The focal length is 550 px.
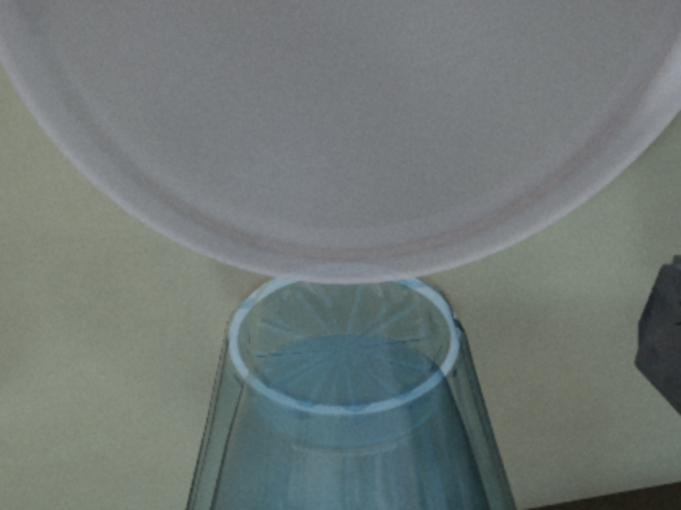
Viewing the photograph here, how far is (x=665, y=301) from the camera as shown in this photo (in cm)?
6.9

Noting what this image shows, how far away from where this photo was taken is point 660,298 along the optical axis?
70 millimetres

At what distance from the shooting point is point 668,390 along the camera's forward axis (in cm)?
6.8

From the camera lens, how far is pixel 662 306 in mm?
70

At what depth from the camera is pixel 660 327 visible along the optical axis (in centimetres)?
7.0

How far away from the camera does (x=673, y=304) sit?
6.8cm

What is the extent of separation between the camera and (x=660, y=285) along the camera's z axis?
0.070 m

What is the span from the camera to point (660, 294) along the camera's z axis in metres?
0.070

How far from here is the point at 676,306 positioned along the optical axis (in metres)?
0.067
